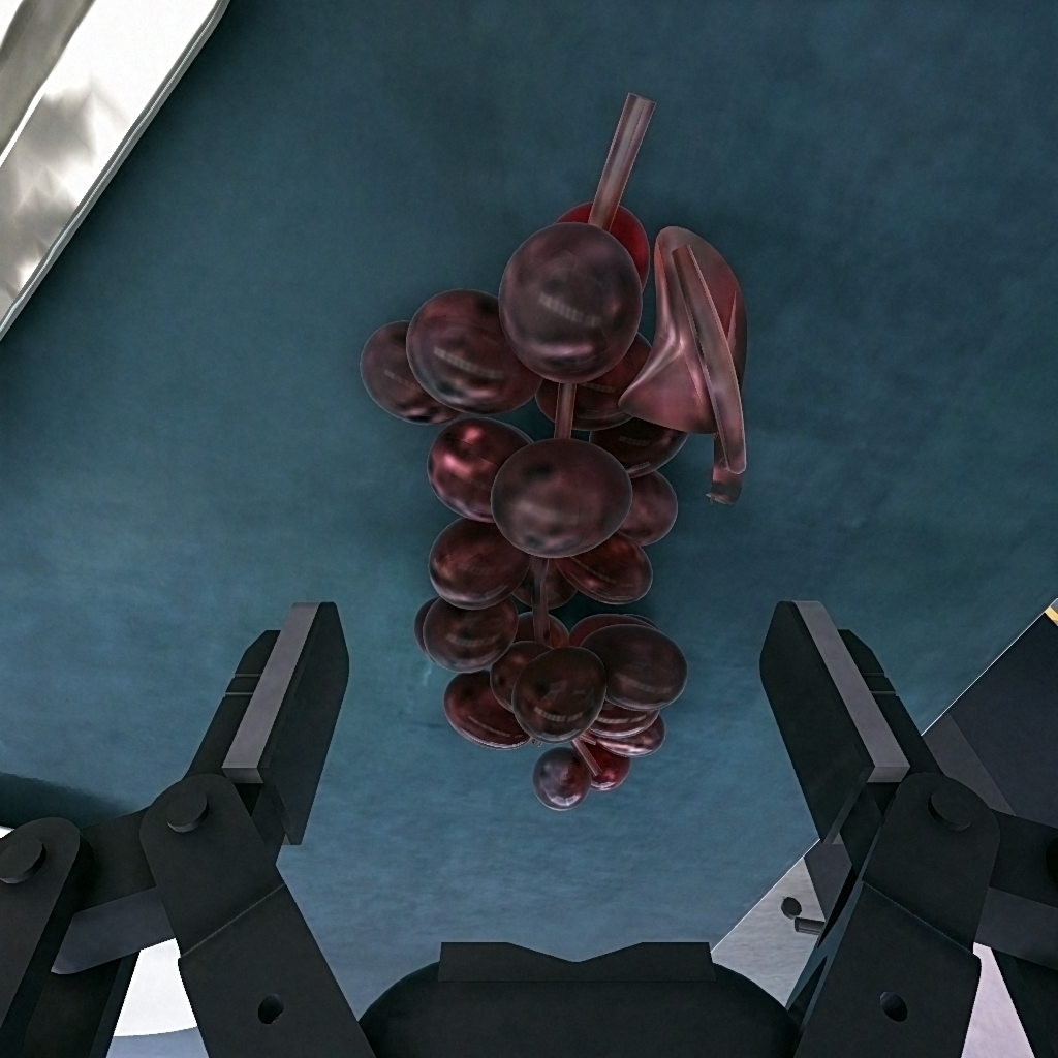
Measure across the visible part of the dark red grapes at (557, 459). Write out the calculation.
Actual span ≈ 4.8 cm
Endpoints: (430, 486), (742, 421)
Apparent span = √((742 − 430)² + (486 − 421)²) = 319 px
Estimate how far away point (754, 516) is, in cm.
15.2
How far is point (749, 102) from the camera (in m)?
0.104
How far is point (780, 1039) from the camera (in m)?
0.066
